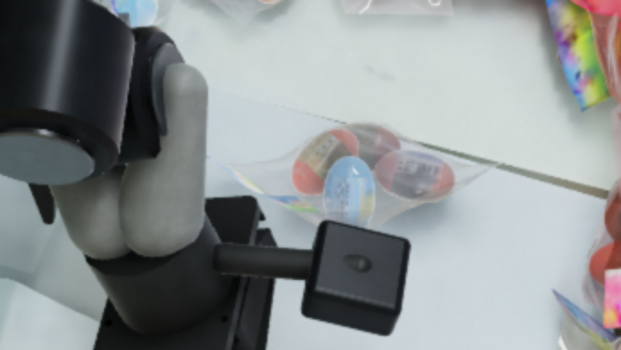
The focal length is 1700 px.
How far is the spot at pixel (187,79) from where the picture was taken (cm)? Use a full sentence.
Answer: In camera coordinates, the spot at pixel (187,79) has a depth of 70.6 cm.
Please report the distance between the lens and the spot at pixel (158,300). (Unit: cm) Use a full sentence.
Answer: The depth of the spot at pixel (158,300) is 74.1 cm.
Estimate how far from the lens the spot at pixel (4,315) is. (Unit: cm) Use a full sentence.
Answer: In this image, the depth of the spot at pixel (4,315) is roughly 89.7 cm.
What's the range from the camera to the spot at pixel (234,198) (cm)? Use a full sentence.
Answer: In this image, the depth of the spot at pixel (234,198) is roughly 80.3 cm.
